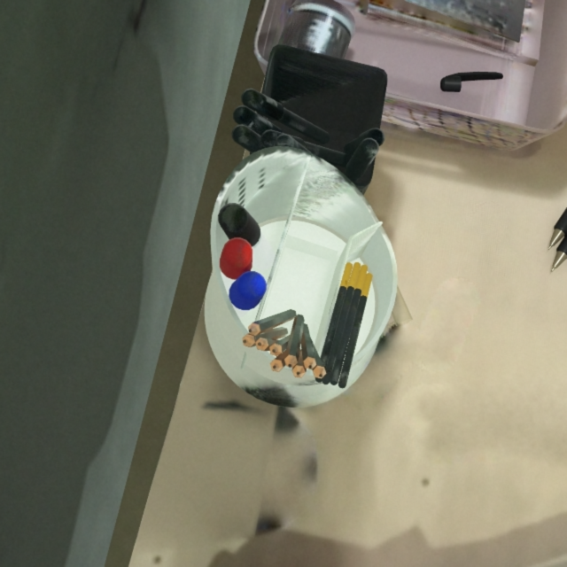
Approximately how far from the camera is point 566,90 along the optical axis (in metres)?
0.68

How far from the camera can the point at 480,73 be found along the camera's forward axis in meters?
0.74

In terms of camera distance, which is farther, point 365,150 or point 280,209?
point 280,209

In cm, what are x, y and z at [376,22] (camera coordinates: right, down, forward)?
(7.3, -20.3, 75.4)

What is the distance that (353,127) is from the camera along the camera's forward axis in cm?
71.5

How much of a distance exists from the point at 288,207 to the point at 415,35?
20.5 centimetres

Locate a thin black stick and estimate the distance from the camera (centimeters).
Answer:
[341, 318], 60.7 centimeters

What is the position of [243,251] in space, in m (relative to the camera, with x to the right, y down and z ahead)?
(-0.021, -0.017, 0.502)

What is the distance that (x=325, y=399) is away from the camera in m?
0.66

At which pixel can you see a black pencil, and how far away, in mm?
[295,332], 576 mm

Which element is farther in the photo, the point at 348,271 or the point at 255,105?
the point at 348,271

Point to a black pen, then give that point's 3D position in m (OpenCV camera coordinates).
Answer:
[366,153], at (0.048, -0.075, 0.561)

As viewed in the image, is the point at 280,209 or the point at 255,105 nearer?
the point at 255,105

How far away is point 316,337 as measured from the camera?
2.079 feet

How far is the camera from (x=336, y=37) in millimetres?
711

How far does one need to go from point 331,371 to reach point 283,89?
222 millimetres

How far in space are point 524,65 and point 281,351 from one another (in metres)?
0.38

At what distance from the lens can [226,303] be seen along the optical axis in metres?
0.53

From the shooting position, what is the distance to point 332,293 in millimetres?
601

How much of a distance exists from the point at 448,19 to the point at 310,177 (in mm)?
230
